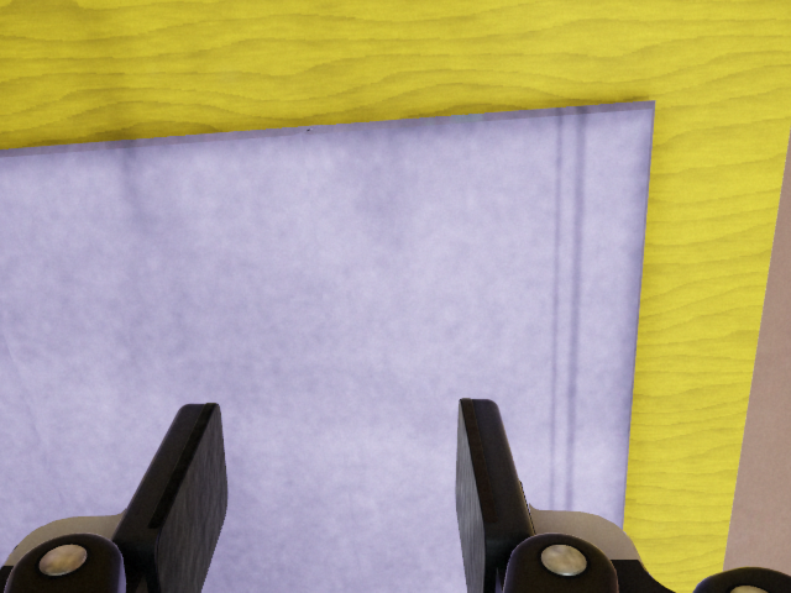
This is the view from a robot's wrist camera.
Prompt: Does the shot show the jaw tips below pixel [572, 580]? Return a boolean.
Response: False.

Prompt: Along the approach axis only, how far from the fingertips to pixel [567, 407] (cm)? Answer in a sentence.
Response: To be level with pixel [567, 407], the gripper must still advance 4.4 cm.

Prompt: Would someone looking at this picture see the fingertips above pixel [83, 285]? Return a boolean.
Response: False.

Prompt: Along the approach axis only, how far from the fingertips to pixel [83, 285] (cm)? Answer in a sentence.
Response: To be level with pixel [83, 285], the gripper must still advance 4.2 cm.

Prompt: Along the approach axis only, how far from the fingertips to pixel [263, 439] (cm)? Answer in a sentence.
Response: To be level with pixel [263, 439], the gripper must still advance 4.5 cm.

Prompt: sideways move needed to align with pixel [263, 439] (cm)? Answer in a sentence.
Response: The horizontal offset in the image from the tool tip to pixel [263, 439] is 2.2 cm left.

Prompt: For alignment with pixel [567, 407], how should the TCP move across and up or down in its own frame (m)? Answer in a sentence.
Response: The in-plane displacement from the gripper axis to pixel [567, 407] amounts to 0.051 m right and 0.017 m down.

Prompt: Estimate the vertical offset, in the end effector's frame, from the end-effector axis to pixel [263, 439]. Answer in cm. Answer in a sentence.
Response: The up/down offset of pixel [263, 439] from the tool axis, in the gripper frame, is 2.7 cm down.

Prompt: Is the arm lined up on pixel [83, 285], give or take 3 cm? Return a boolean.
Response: False

